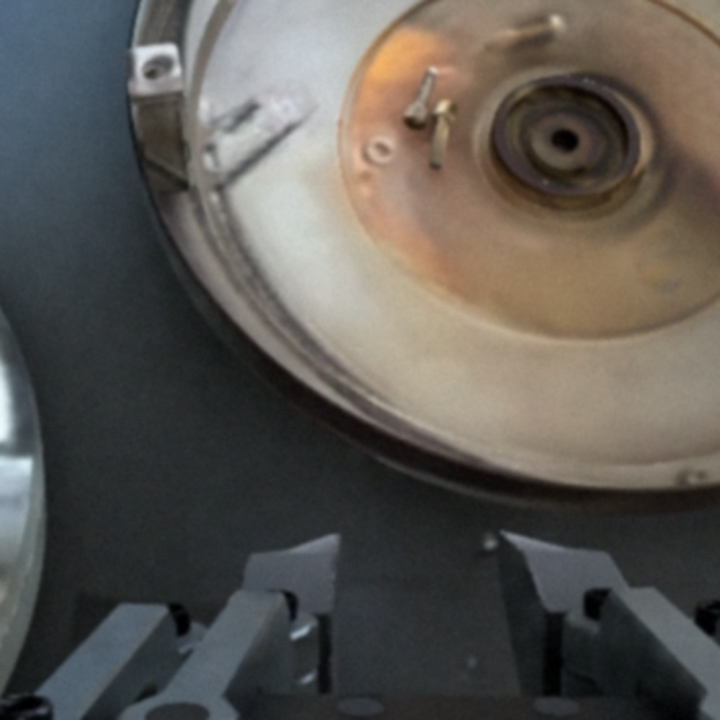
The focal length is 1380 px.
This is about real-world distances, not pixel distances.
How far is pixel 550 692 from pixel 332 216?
6.70 inches

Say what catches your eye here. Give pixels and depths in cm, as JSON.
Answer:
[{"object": "round metal cover", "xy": [619, 55], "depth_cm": 35.5}]

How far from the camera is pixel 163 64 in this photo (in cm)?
28.4

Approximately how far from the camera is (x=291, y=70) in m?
0.342

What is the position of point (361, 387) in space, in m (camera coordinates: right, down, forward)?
(0.000, 0.006, 0.300)

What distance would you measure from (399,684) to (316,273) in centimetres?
9.6

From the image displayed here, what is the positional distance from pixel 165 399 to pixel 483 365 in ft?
0.260

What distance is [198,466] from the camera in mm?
329

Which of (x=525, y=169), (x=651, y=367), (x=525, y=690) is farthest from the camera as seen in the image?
(x=525, y=169)

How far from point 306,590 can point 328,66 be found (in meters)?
0.193

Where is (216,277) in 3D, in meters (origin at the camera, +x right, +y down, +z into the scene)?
(-0.031, -0.018, 0.302)

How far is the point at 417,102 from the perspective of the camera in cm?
33.9

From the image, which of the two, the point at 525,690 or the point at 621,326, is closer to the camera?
the point at 525,690

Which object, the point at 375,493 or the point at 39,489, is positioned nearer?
the point at 39,489

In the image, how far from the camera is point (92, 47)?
0.361 m

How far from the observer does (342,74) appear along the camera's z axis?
345 millimetres

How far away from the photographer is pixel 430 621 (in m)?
0.319

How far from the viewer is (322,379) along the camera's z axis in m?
0.292
